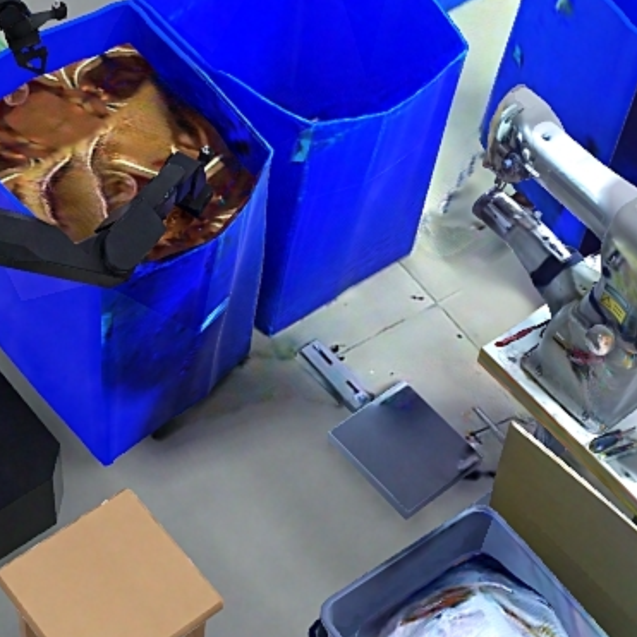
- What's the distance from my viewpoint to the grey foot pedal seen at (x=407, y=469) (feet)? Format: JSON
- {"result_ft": 11.7}
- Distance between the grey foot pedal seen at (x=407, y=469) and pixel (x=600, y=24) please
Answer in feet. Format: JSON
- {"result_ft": 3.8}
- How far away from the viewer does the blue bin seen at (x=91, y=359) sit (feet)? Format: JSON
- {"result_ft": 10.4}
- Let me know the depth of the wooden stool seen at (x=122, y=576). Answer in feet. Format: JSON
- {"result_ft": 9.3}
